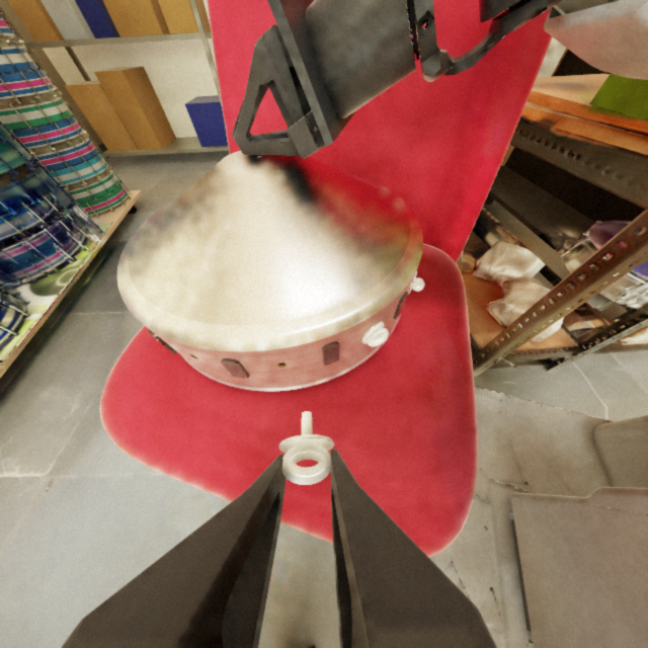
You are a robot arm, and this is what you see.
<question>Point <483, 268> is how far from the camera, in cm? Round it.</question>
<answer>The camera depth at point <483, 268> is 77 centimetres.</answer>
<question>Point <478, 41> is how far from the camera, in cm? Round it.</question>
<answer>The camera depth at point <478, 41> is 25 centimetres.</answer>
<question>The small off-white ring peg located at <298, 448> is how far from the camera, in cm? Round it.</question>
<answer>The camera depth at the small off-white ring peg located at <298, 448> is 10 centimetres.</answer>
